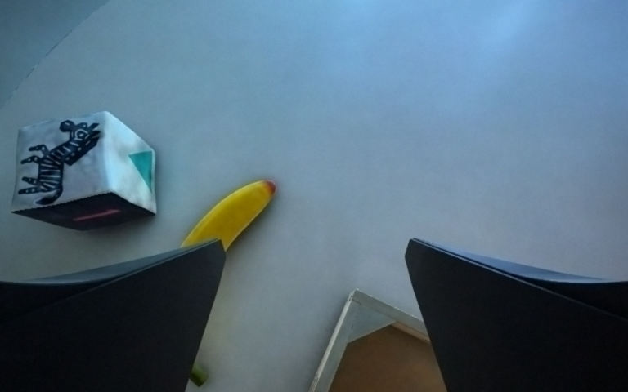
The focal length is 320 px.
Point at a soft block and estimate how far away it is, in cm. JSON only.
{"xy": [64, 189], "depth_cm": 24.7}
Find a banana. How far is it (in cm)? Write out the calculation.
Pixel: (226, 228)
Edge pixels: (216, 205), (242, 229)
Apparent size = sqrt((242 - 216)^2 + (229 - 205)^2) = 35 px
Physical size ≈ 3.2 cm
Depth = focal length * physical size / apparent size = 320 * 3.2 / 35 = 29.3 cm
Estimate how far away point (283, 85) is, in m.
0.384
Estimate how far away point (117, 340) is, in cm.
6.3
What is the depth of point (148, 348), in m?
0.074
